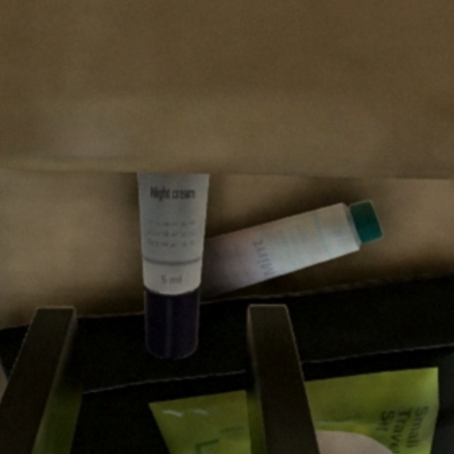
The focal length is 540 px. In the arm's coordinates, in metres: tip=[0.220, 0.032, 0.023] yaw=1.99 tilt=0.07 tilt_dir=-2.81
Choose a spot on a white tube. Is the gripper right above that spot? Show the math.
White tube: pixel (311, 233)
Spot straight below the gripper: (172, 221)
Gap right in the image ≈ 0.042 m
Gap up in the image ≈ -0.006 m
Image right, in the arm's axes = (cos(yaw), sin(yaw)) = (cos(1.99), sin(1.99)) = (-0.407, 0.913)
Image up, in the arm's axes = (-sin(yaw), cos(yaw)) = (-0.913, -0.407)
Move = gap right × image right + gap up × image up = 0.042 × (-0.407, 0.913) + (-0.006) × (-0.913, -0.407) = (-0.012, 0.041) m
New position = tip + move = (0.220, 0.032) + (-0.012, 0.041) = (0.208, 0.073) m
Length of the move = √((-0.012)² + 0.041²) = 0.043 m
Lined up (within 0.02 m)? 0.043 ≥ 0.02, so no
